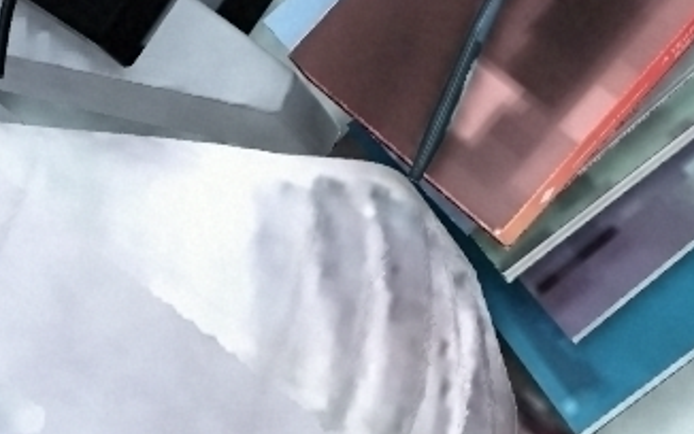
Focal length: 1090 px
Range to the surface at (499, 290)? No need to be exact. 56 cm.
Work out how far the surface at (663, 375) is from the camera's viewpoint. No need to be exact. 54 cm.
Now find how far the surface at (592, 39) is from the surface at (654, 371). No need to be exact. 17 cm.
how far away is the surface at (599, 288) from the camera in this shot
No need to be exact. 53 cm.
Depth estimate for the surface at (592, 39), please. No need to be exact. 49 cm.
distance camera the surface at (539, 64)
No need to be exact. 49 cm.
